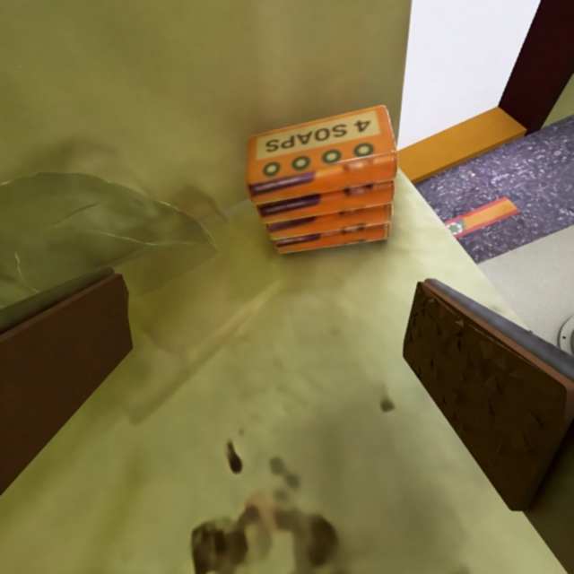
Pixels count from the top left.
Between point (552, 220) and the orange soap pack at (331, 183), what's the distance? (in mm) 1424 millimetres.
How much extra distance from the camera does point (536, 305) have compared with the orange soap pack at (331, 183)? (in mm) 537 millimetres.
At what distance from the camera does point (478, 135) appear? (in mm) 1332 millimetres.
